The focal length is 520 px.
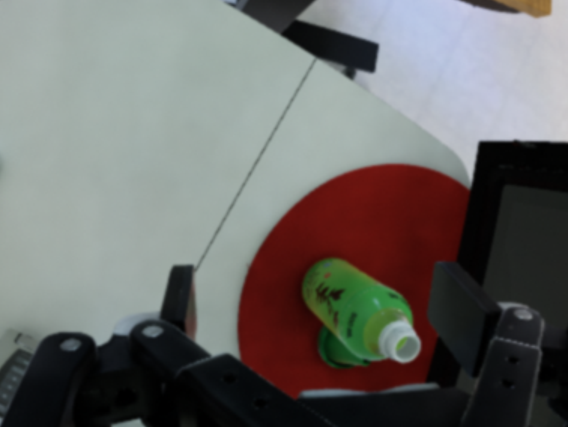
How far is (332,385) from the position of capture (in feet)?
1.997

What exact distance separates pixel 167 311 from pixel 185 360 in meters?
0.028

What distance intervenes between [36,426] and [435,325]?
4.94 inches

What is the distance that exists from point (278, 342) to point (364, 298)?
0.589 ft

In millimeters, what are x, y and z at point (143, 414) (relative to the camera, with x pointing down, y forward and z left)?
(47, 112, 33)

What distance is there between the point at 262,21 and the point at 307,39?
0.206m

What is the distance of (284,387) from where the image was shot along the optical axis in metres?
0.594

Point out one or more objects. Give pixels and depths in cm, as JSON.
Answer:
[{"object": "green bottle", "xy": [374, 324], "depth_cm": 42.2}]

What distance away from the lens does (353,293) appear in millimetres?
455

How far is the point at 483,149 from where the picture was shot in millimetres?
579

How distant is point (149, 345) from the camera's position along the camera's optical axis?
106 millimetres

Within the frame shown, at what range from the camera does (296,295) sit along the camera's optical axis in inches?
22.93

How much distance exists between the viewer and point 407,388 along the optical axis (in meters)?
0.100

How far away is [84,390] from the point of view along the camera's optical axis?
0.104 metres

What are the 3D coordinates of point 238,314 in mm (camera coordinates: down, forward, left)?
(113, 570, 51)
